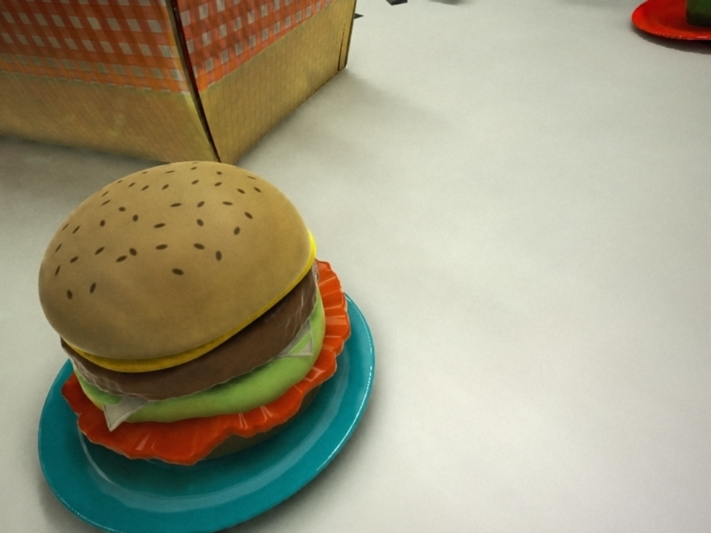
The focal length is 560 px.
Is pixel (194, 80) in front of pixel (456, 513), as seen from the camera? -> no
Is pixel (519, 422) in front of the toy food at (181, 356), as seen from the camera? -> no
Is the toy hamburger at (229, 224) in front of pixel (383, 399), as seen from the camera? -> yes
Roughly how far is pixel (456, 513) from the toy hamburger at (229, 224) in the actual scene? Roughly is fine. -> approx. 4in
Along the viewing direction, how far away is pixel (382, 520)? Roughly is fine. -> approx. 6in
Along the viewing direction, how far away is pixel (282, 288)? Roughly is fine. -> approx. 5in
